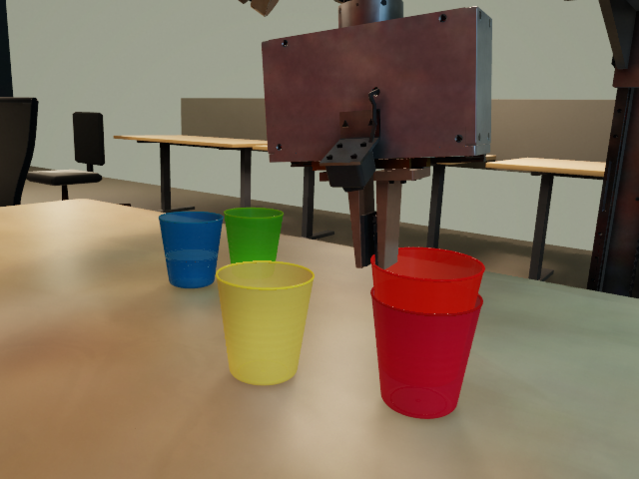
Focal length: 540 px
camera to the red plastic cup seen at <411, 352> distance pls
Answer in a sentence. -> The red plastic cup seen at <411, 352> sits about 35.4 cm away.
What's the depth of the orange-red plastic cup seen at <441, 272> in this frame? Tell me briefly. -> About 40.4 cm from the camera.
Estimate the true distance between the green plastic cup seen at <254, 232> and the yellow plastic cup seen at <262, 323>. Tell me briefly. -> 27.3 cm or so.
depth of pixel <180, 300>
Tell me briefly. -> 58.6 cm.
Is it the case that the green plastic cup seen at <254, 232> is closer to the camera than the yellow plastic cup seen at <262, 323>? -> No.
What's the camera depth reading for the blue plastic cup seen at <197, 265>? Tell me briefly. -> Looks like 61.7 cm.
Is it more than 40 cm from the camera to pixel <25, 272>? -> Yes.
Kindly provide the distance between pixel <25, 272> and the blue plastic cup seen at <197, 265>. Tell me briefly. -> Somewhere around 22.9 cm.
